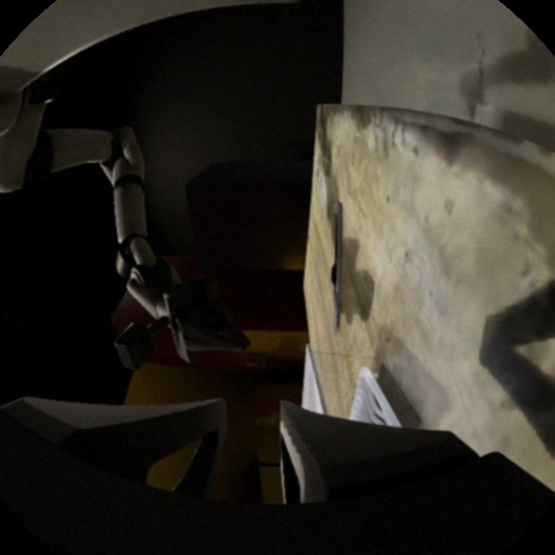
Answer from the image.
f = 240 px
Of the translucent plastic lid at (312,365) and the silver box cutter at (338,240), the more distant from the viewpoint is the silver box cutter.
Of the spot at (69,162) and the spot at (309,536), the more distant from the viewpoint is the spot at (69,162).
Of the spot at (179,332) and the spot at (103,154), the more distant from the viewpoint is the spot at (103,154).
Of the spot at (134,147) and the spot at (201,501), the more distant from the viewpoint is the spot at (134,147).
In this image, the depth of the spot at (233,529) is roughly 11 millimetres.
